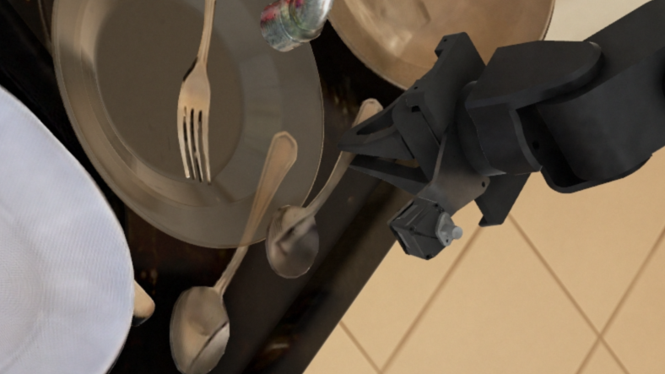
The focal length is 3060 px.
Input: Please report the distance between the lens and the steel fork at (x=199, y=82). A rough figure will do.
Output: 1.9 m, roughly.
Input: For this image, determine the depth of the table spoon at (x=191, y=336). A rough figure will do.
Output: About 1.8 m.
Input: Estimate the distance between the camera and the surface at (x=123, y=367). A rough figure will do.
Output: It's 1.8 m away.
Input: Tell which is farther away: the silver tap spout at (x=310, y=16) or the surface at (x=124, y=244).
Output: The surface at (x=124, y=244) is the farther one.
